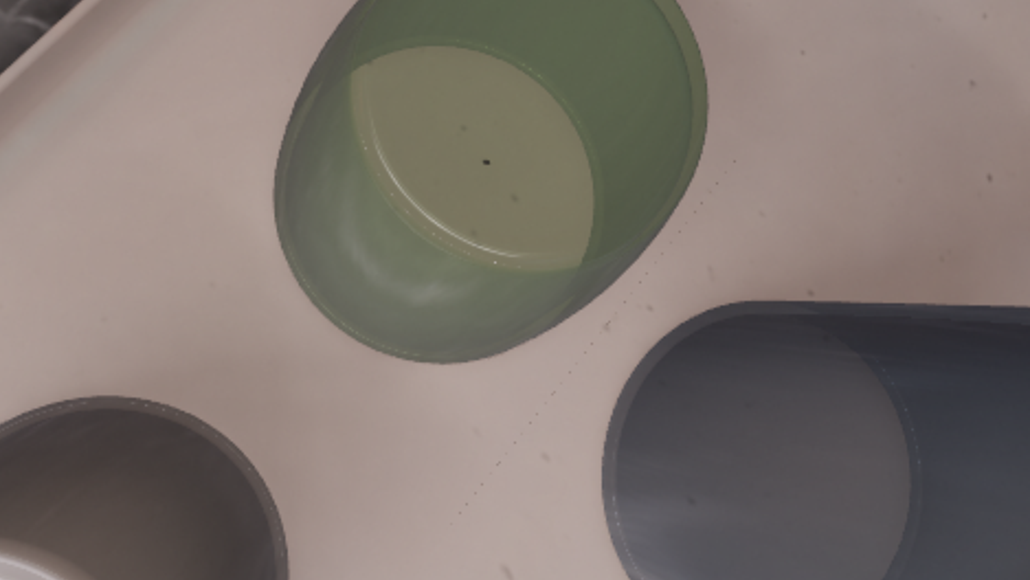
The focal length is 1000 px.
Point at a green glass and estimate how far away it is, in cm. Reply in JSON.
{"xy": [471, 128], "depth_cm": 13.9}
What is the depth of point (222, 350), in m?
0.218
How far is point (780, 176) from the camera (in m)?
0.255
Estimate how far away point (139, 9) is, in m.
0.222
